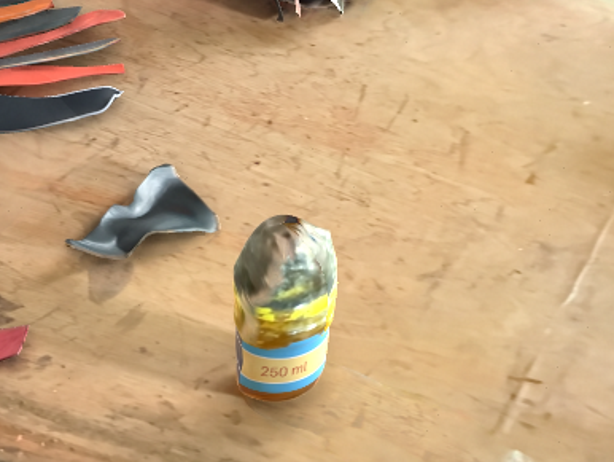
[INFO] the coral-red strip at <83, 23> camera range: 6 feet.
[INFO] depth to the point at <86, 282>: 5 feet.
[INFO] the point at <73, 180> camera range: 5 feet.
